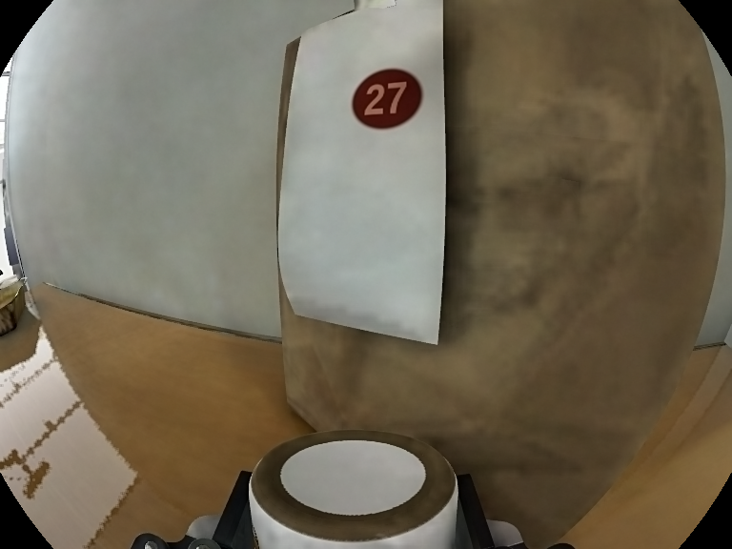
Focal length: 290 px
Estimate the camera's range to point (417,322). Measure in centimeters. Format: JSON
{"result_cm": 11.8}
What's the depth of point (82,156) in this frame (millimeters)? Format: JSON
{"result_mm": 325}
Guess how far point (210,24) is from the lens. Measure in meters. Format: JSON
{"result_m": 0.225}
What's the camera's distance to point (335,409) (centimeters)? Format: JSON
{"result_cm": 19.0}
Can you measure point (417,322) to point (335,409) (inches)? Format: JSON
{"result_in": 4.5}
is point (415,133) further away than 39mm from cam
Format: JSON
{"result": true}
